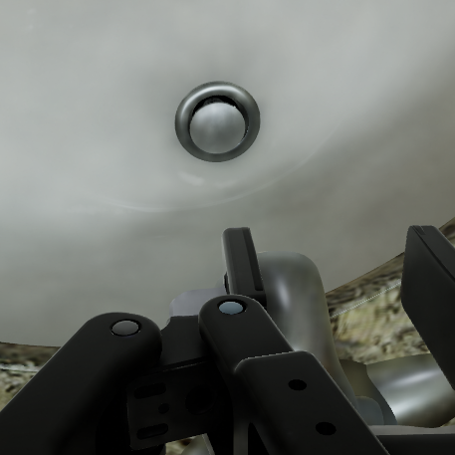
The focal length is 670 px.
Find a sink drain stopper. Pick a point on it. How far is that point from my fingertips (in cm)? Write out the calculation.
Where the fingertips would meet: pixel (324, 260), depth ~ 16.6 cm
Sink drain stopper: pixel (211, 133), depth ~ 43.1 cm
Ahead = object depth - fingertip depth = 43.1 - 16.6 = 26.5 cm
Right of the fingertips ~ -1.9 cm
Down from the fingertips ~ -5.0 cm
Distance = sqrt(ahead**2 + right**2 + down**2) = sqrt(26.5**2 + (-1.9)**2 + (-5.0)**2) = 27.0 cm
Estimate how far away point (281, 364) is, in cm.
9.4
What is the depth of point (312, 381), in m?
0.090
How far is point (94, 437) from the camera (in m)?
0.097
